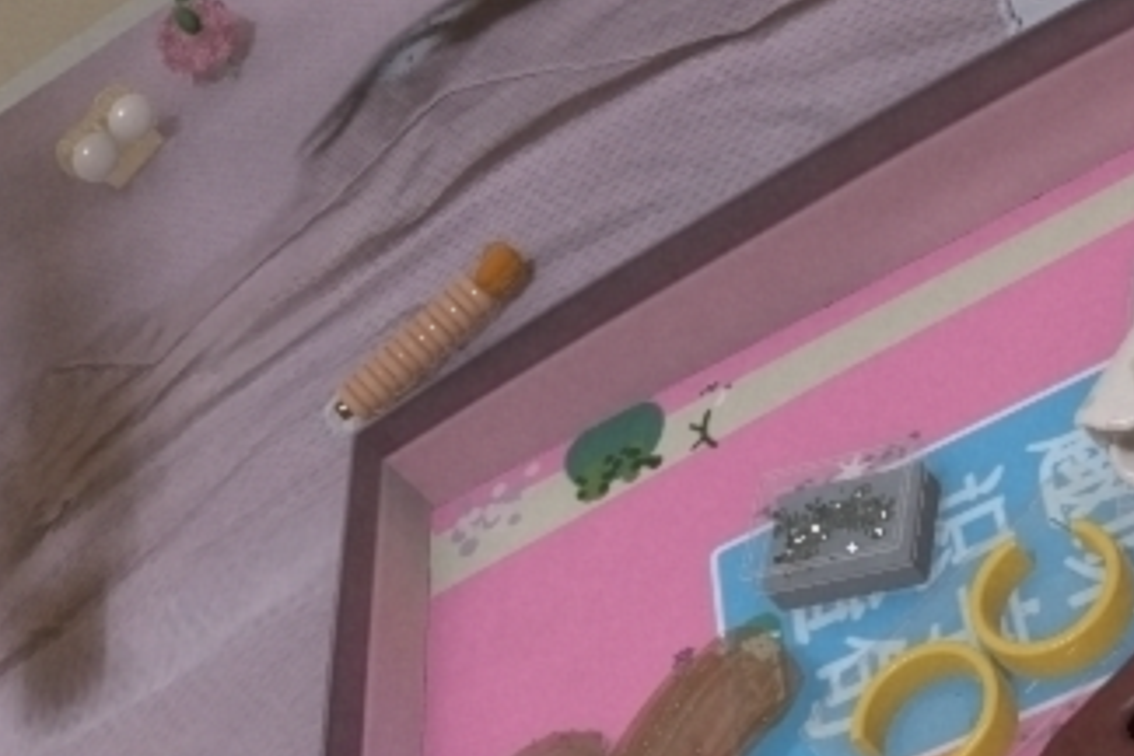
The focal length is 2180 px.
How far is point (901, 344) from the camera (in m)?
0.591
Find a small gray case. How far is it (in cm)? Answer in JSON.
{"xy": [869, 530], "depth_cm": 52.5}
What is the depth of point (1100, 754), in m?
0.444
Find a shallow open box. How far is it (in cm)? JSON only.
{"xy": [981, 155], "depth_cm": 59.7}
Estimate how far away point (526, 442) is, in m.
0.660
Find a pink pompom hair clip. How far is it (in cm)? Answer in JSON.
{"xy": [211, 47], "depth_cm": 96.8}
